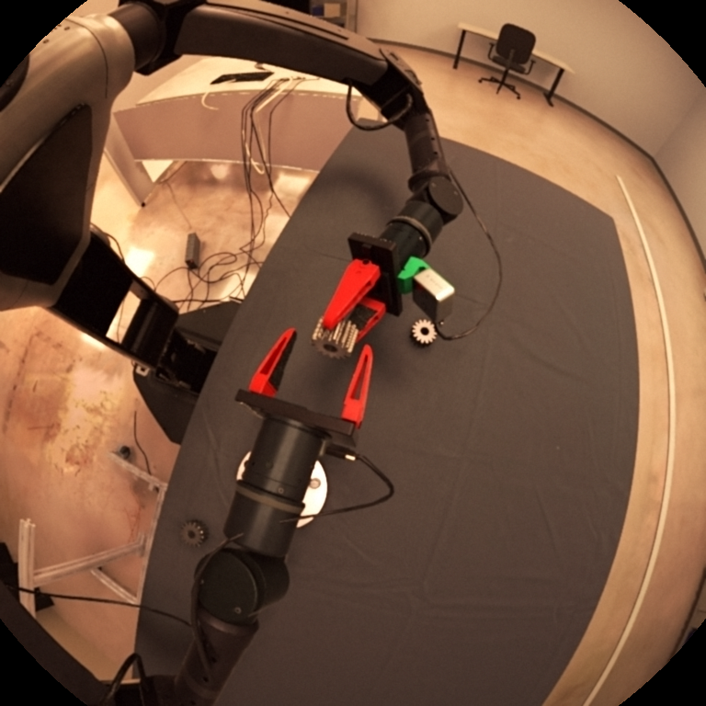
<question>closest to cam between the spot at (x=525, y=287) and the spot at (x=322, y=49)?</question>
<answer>The spot at (x=322, y=49) is nearer.</answer>
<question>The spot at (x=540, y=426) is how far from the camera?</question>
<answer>Estimated at 46.2 centimetres.</answer>
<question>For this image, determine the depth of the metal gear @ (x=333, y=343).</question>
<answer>That's 28.1 centimetres.</answer>
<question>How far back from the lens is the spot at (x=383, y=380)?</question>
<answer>It's roughly 48.1 centimetres from the lens.</answer>
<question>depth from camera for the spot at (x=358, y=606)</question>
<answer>About 36.0 centimetres.</answer>
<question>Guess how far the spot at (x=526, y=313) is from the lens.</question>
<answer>53.3 centimetres from the camera.</answer>
